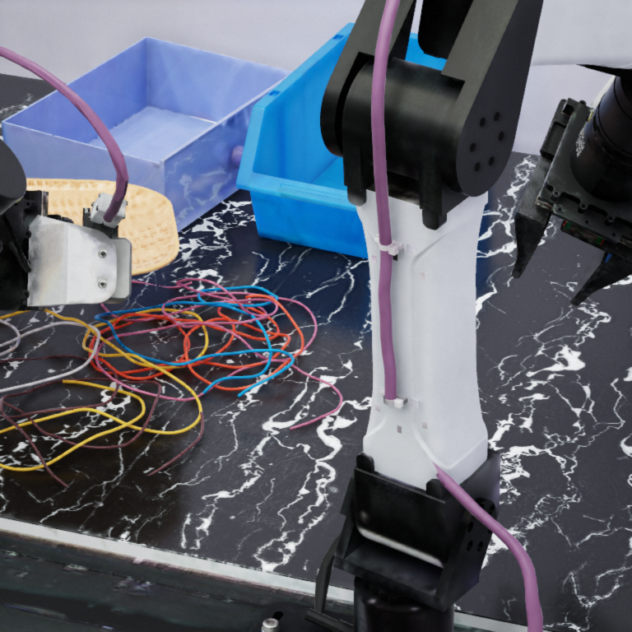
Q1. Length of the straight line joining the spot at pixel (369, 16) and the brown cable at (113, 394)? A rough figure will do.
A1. 0.6 metres

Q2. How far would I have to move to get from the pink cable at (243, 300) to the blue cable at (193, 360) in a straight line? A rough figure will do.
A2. 0.1 metres

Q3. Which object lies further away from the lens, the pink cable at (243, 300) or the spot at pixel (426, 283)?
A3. the pink cable at (243, 300)

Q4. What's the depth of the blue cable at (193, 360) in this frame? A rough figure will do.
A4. 2.0 metres

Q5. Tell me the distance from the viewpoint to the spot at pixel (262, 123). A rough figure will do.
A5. 2.1 metres

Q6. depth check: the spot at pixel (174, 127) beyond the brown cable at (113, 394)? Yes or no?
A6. yes

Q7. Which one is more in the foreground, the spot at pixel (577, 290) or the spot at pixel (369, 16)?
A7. the spot at pixel (369, 16)

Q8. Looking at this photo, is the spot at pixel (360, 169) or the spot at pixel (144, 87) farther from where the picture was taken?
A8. the spot at pixel (144, 87)

